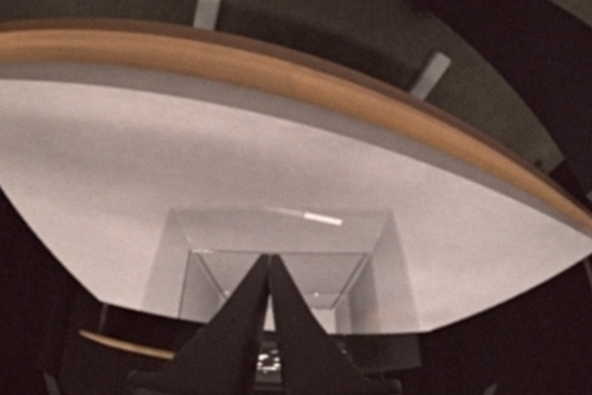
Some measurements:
Which way is the spot at pixel <259, 119> from the fingertips, left or right, and how far in mm? Return JSON. Positive means left. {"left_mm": 5}
Which way is the spot at pixel <557, 215> from the fingertips, left or right, and how far in mm? Return JSON. Count left as positive. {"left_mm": -293}
Which way is the spot at pixel <448, 225> from the fingertips, left or right, and how far in mm? Return JSON. Use signs: + is left. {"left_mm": -136}
